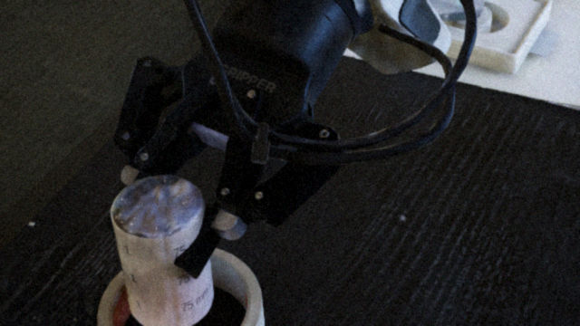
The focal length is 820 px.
<question>I'm trying to figure out if the spot at pixel [72, 170] or the spot at pixel [292, 67] is closer to the camera. Which?</question>
<answer>spot at pixel [292, 67]</answer>
<question>Determine whether the bandage roll seen at [153, 288] is located at a distance greater than 1000 mm from the camera. Write 1 for yes and 0 for no.</question>
<answer>0</answer>
<question>Give me the depth of the spot at pixel [379, 287]. (in mm)</question>
<answer>517</answer>
<question>whats closer to the camera the spot at pixel [18, 100] or the spot at pixel [304, 136]</question>
<answer>spot at pixel [304, 136]</answer>
<question>What's the as-the-crow-flies distance from the spot at pixel [304, 136] to the spot at pixel [379, 287]? (in mm)</question>
<answer>134</answer>
<question>From the camera, how far is the spot at pixel [43, 135]? (in mm)</question>
<answer>1796</answer>
<question>I'd like the distance from the camera to the spot at pixel [25, 109]. (in mm)</question>
<answer>1870</answer>
